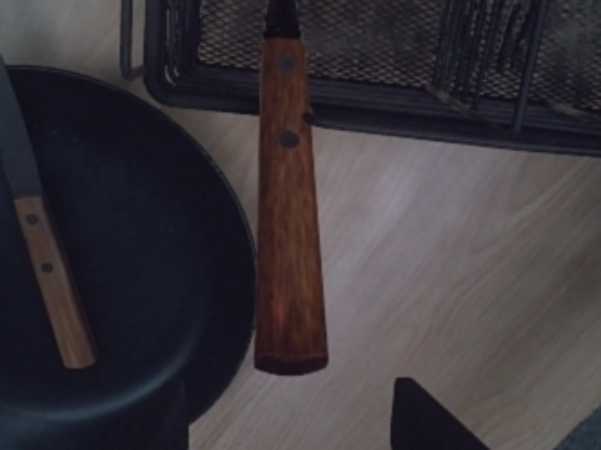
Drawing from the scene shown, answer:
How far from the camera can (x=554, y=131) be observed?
19.4 cm

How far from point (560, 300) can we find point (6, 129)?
0.296 m

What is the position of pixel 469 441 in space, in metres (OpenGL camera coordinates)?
(0.022, -0.029, -0.085)

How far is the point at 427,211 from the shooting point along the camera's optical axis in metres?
0.337

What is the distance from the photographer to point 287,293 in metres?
0.148

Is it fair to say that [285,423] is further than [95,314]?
Yes

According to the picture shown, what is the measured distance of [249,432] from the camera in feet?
1.243

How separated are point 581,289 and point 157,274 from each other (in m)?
0.230

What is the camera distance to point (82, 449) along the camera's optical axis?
351 millimetres

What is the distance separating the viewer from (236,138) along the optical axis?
0.322 metres

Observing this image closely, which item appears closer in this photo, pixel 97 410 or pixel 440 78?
pixel 440 78

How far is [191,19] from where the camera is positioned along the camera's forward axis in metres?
0.252

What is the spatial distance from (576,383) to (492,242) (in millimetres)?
105

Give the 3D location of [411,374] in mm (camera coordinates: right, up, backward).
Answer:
(63, -86, -369)

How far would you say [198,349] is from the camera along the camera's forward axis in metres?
0.345

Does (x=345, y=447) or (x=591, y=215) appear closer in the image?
(x=591, y=215)

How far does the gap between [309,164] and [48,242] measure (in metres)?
0.190
